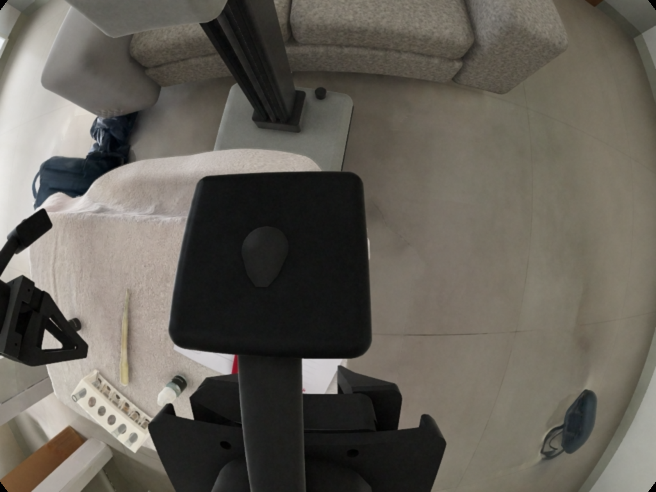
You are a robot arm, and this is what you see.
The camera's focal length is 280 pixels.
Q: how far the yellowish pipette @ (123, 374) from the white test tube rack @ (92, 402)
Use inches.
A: 3.8 in
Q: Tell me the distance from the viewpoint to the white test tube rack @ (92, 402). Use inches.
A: 10.9 in
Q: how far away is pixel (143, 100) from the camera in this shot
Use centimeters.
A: 84.5 cm
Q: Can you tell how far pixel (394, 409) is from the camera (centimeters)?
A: 9.8 cm
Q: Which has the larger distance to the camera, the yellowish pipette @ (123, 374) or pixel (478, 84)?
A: pixel (478, 84)
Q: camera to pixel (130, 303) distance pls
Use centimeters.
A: 30.4 cm
